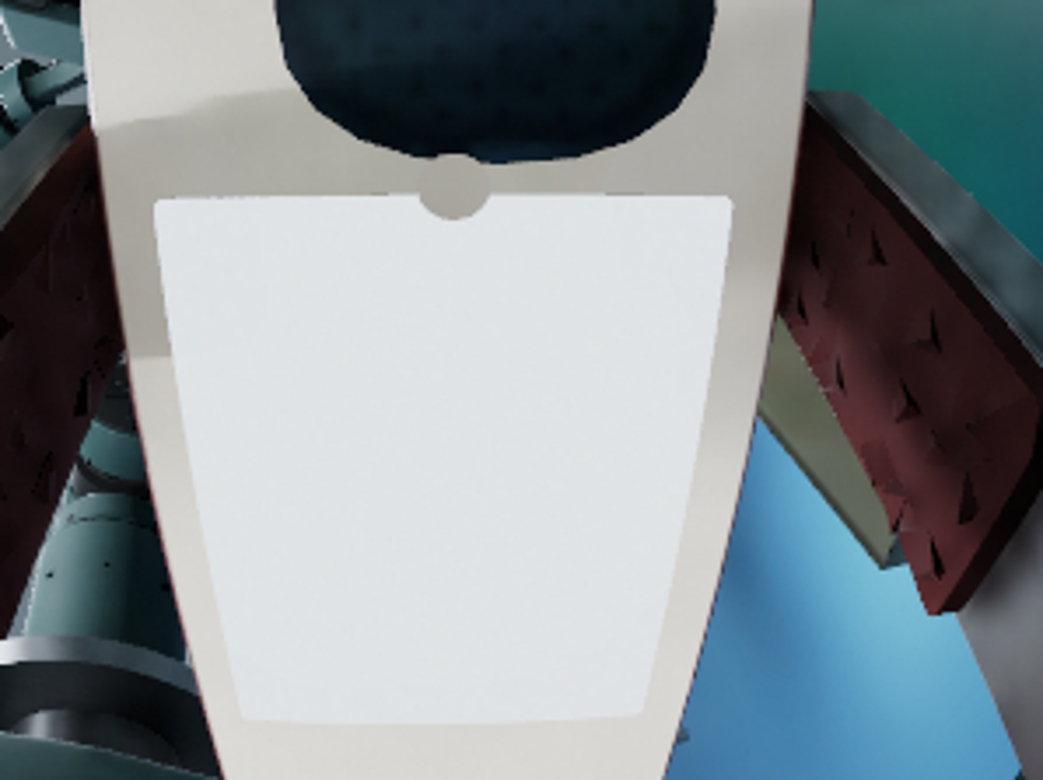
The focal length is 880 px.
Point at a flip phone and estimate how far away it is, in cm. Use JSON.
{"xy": [470, 85], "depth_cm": 6.0}
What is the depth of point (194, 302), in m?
0.07
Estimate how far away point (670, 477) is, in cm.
7.3
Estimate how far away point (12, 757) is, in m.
0.30
